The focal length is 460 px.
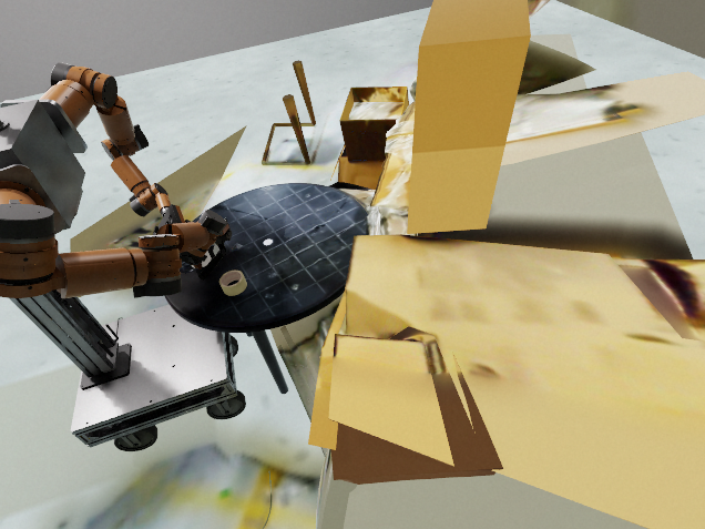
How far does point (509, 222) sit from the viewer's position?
157.8 centimetres

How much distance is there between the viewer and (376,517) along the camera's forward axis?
1.141 m

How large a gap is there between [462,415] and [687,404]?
0.500 metres

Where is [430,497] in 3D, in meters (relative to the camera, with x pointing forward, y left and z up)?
(1.151, -0.199, -0.584)

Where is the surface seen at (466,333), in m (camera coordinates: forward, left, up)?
(1.221, -0.309, -0.185)

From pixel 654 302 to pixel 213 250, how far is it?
1.594 metres

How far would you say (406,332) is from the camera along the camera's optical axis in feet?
4.250

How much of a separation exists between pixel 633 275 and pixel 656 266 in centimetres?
8.2

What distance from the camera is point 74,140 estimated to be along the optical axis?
1.628m

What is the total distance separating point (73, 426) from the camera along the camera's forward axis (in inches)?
72.69

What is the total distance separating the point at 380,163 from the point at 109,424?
190.5cm

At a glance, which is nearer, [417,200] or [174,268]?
[174,268]

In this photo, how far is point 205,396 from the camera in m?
1.956

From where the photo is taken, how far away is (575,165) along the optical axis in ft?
5.758

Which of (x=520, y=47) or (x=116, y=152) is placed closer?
(x=520, y=47)

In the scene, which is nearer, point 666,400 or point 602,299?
point 666,400

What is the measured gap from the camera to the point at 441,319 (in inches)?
49.84
